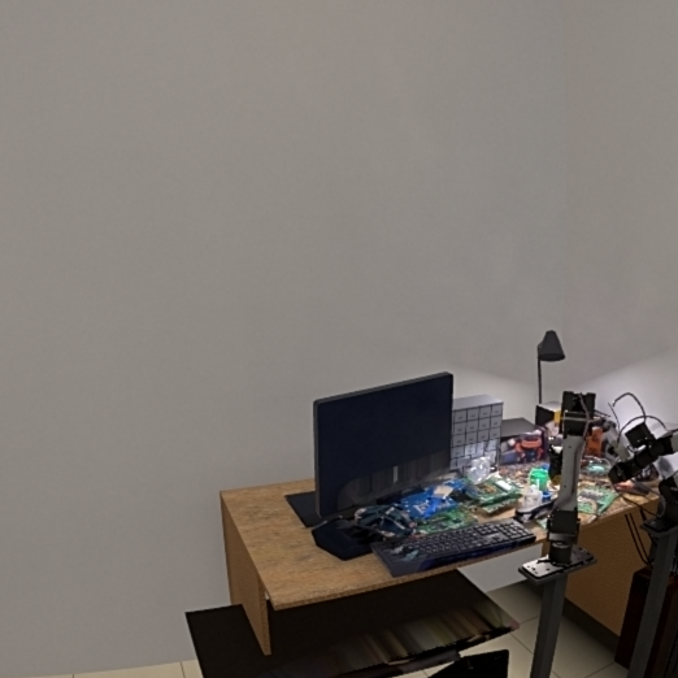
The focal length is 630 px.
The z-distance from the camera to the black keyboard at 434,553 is 1.54 metres.
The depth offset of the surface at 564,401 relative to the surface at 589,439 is -0.53 metres.
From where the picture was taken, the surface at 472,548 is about 1.57 metres away.
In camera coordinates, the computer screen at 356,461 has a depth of 1.70 metres.
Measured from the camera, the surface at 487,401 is 2.11 metres away.
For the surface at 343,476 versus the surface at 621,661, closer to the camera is the surface at 343,476.
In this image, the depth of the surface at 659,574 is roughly 1.68 metres.
